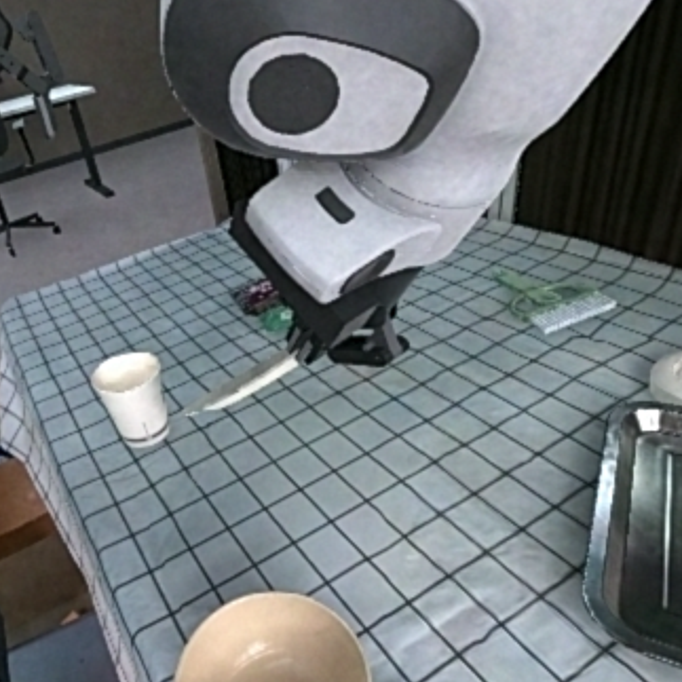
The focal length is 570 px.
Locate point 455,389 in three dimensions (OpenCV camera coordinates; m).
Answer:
(0.108, 0.056, 0.633)

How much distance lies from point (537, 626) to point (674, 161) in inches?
23.78

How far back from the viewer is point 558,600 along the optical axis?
0.423m

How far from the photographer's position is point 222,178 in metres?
1.794

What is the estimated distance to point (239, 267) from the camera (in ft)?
3.144

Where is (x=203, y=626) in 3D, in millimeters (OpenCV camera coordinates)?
(-92, 186, 346)

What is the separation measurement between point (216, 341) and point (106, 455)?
236 mm

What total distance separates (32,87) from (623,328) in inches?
26.02

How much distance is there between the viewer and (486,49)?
0.728 feet

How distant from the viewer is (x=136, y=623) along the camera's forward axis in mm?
405

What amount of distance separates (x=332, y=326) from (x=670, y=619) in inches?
12.07

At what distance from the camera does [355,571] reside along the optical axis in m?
0.445

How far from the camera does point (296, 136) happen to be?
0.725ft

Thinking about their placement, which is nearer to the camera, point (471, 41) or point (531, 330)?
point (471, 41)

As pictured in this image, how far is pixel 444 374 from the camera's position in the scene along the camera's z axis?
0.656 metres

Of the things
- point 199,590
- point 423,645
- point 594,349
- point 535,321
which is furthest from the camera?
point 535,321
